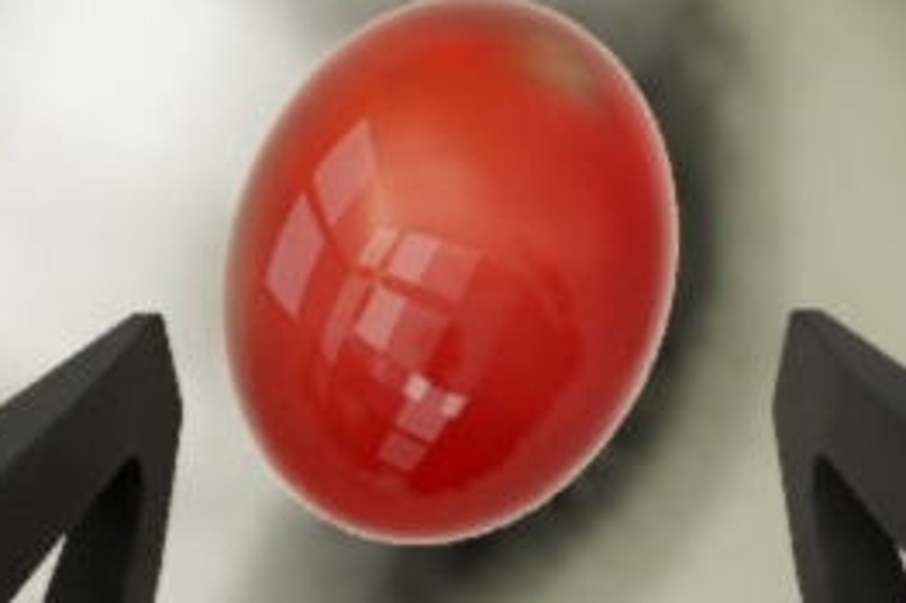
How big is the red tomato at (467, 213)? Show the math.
True size ≈ 7.0 cm
Edges: (361, 533), (537, 5)
Size in the image = √((537 − 361)² + (533 − 5)²) = 557 px
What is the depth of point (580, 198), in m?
0.134
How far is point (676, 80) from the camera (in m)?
0.176
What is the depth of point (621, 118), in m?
0.142
